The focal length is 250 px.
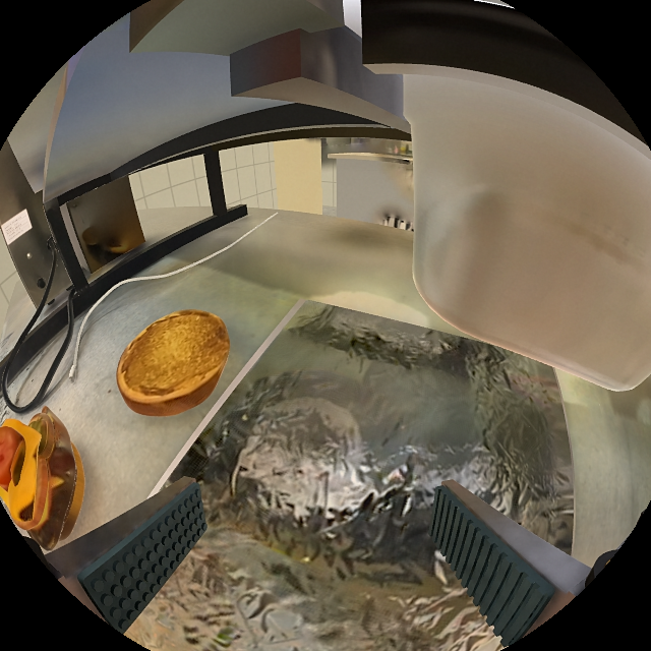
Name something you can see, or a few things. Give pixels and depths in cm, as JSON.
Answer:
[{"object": "wrapping paper", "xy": [272, 339], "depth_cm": 24.7}, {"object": "black cable", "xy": [70, 332], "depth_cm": 22.7}, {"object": "white cable", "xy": [72, 372], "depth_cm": 19.5}, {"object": "brown bun", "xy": [194, 350], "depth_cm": 21.0}, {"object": "burger patty", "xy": [59, 434], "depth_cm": 11.0}]

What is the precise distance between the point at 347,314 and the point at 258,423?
14.8cm

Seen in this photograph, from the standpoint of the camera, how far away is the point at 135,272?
0.383 metres

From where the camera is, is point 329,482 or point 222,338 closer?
point 329,482

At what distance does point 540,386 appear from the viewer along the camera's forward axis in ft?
0.607

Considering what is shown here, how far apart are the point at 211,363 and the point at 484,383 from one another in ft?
0.788

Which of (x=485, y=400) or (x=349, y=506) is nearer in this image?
(x=349, y=506)

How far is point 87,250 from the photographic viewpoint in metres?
0.385

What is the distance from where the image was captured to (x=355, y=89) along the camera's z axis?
41mm

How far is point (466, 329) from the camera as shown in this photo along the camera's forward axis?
3.21 inches

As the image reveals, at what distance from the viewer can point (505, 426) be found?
160 millimetres

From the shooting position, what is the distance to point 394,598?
8.0 centimetres

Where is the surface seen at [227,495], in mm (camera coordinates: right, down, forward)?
(-64, 111, 132)

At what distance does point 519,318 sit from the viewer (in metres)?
0.065

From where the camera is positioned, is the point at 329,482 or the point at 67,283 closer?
the point at 329,482

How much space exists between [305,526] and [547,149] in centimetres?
19.3

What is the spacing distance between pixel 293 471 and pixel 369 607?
105mm

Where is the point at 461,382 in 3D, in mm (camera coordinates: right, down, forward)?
(120, 51, 198)
